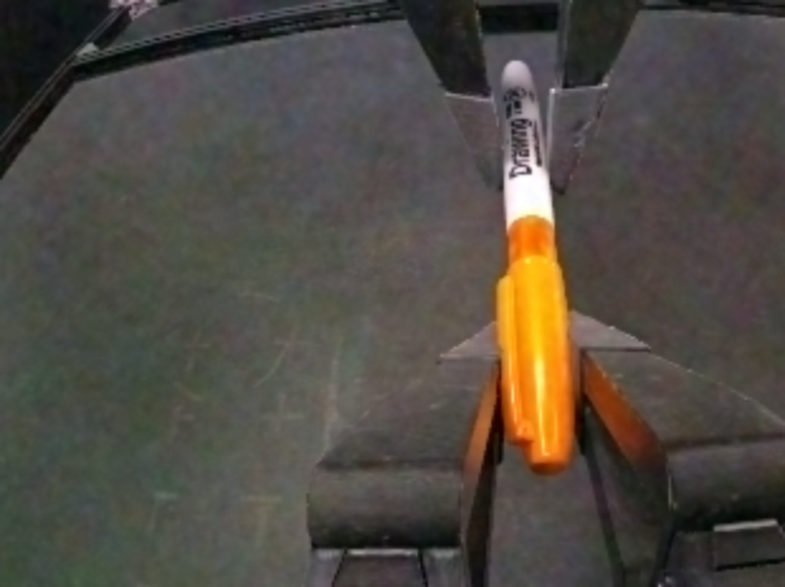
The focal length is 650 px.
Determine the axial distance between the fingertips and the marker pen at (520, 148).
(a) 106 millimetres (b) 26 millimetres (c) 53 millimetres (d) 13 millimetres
c
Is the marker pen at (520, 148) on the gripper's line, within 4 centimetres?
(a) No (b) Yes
b
